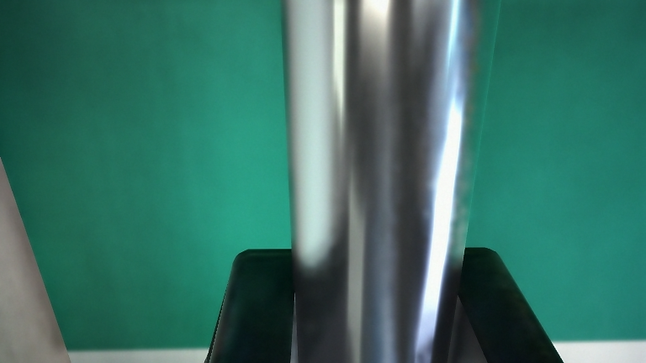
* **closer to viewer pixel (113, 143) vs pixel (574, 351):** pixel (113, 143)
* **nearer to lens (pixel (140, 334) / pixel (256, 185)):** pixel (256, 185)
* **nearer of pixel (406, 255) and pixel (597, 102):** pixel (406, 255)
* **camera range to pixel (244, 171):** 143 mm
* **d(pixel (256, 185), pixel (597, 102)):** 77 mm
